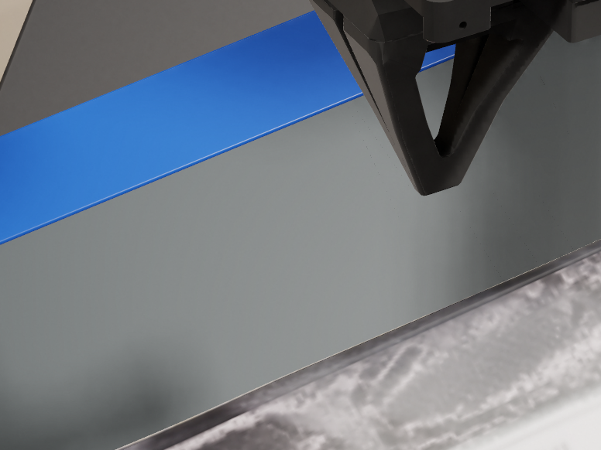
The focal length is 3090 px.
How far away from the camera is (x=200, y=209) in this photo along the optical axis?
3.891 feet

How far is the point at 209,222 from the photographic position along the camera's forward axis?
1184mm

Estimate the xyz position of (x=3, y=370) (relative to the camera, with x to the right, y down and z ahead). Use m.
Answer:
(-0.110, 0.054, 1.150)

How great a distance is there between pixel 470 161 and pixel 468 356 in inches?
2.70

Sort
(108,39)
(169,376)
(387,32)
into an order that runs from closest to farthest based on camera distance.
(387,32)
(169,376)
(108,39)

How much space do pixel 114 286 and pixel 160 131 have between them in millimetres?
68

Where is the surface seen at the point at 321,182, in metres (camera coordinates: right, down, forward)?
(0.008, -0.016, 1.195)

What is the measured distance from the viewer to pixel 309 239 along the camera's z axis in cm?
118.4

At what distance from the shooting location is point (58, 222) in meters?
1.179

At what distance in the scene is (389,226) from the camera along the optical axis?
3.901ft

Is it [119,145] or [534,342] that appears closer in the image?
[534,342]

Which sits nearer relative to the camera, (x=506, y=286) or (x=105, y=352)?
(x=506, y=286)

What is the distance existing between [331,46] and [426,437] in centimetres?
35.2

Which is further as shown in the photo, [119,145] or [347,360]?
[119,145]

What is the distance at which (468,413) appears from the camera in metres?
0.900

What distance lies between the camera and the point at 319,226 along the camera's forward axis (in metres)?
1.187

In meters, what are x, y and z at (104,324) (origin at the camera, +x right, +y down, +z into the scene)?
(-0.073, 0.037, 1.161)

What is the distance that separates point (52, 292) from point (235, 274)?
0.070 m

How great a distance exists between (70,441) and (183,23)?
2.903 ft

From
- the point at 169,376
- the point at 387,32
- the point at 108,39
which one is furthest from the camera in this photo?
the point at 108,39

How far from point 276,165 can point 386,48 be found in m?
0.320

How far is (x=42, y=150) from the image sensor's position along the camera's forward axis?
119.1cm

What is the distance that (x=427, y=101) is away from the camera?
121.4 centimetres
